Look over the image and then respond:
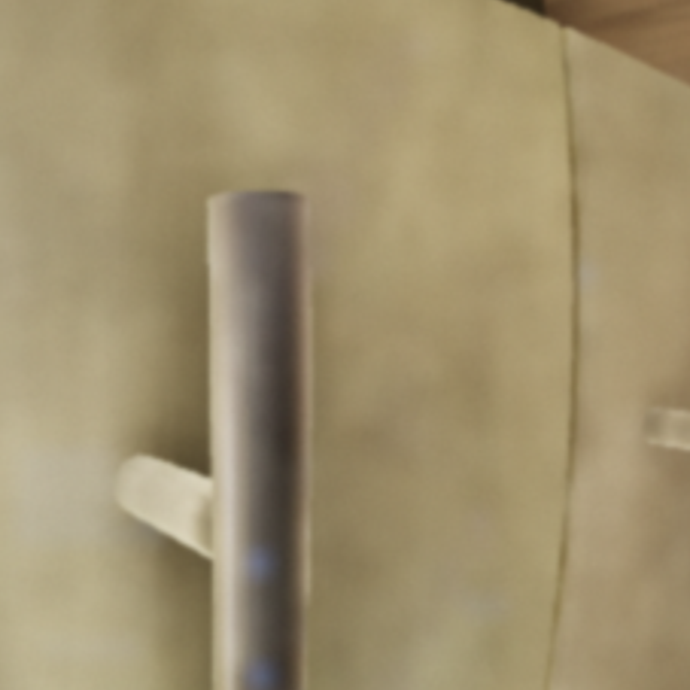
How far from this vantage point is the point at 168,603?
0.104 metres

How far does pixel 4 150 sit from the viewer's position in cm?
9.0

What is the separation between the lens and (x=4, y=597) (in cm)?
9.0

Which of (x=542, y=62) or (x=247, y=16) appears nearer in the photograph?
(x=247, y=16)

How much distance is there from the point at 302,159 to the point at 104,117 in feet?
0.100

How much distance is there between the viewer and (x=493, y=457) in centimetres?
14.1

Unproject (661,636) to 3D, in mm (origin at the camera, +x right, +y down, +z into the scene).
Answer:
(85, 72, 185)

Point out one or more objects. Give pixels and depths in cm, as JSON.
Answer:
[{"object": "cabinet drawer", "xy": [682, 579], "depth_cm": 18.9}]

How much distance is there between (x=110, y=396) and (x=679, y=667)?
0.176m

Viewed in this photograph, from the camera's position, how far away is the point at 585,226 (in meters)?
0.156

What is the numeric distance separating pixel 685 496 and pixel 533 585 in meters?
0.061

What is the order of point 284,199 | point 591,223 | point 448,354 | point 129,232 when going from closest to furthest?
point 284,199 → point 129,232 → point 448,354 → point 591,223

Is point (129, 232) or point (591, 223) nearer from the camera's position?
point (129, 232)

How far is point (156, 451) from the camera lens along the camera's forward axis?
4.03 inches

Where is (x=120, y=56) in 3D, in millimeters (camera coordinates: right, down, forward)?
(-28, -39, 98)

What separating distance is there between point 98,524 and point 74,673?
2.1 centimetres

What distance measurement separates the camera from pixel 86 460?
97 millimetres

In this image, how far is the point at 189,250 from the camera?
105 millimetres
